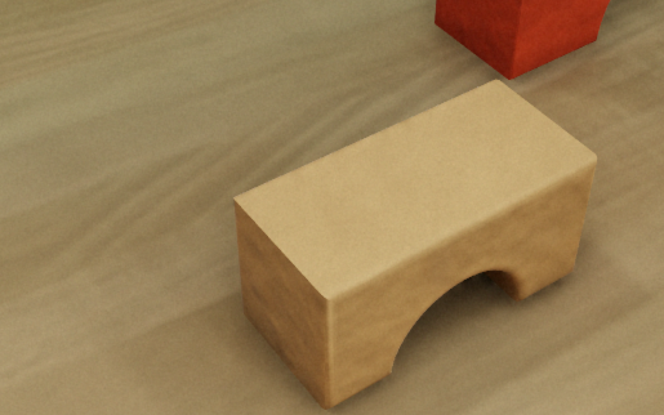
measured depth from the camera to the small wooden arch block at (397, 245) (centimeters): 23
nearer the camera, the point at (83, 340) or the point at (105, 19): point at (83, 340)
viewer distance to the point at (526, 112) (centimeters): 26
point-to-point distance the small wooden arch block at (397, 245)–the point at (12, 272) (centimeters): 10
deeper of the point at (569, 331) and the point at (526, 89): point at (526, 89)
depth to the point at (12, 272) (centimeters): 28
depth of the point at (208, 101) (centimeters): 33
